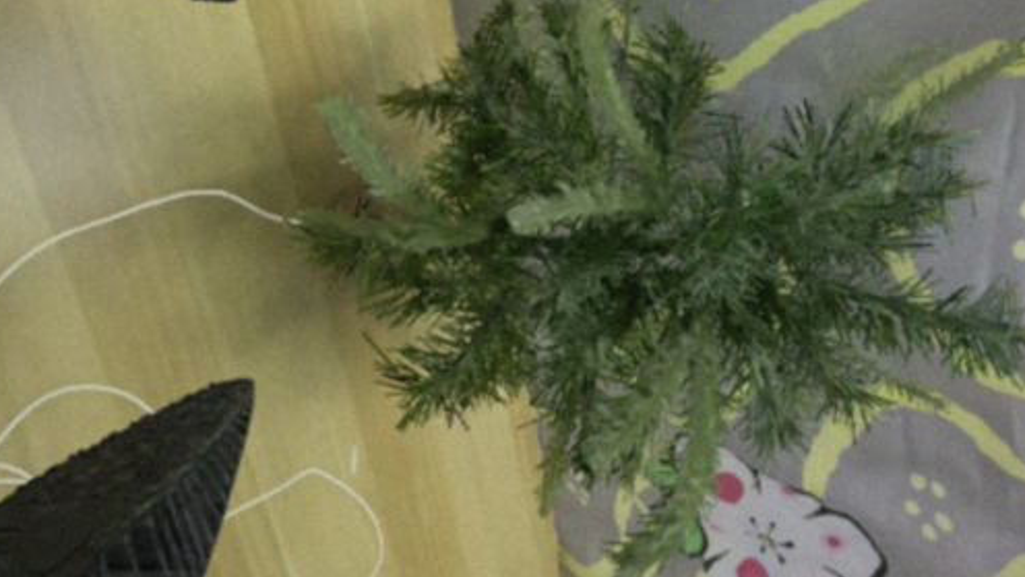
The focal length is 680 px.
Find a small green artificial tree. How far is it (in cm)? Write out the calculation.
Position in the image: (370, 222)
Opposite edges: (389, 386), (1022, 53)
Apparent size = √((1022 - 389)² + (386 - 53)²) = 715 px
Actual size ≈ 30.3 cm
Distance = focal length · actual size / apparent size = 680 · 30.3 / 715 = 28.8 cm
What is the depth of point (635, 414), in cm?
25.1
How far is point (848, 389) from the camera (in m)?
0.29
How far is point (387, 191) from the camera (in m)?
0.28
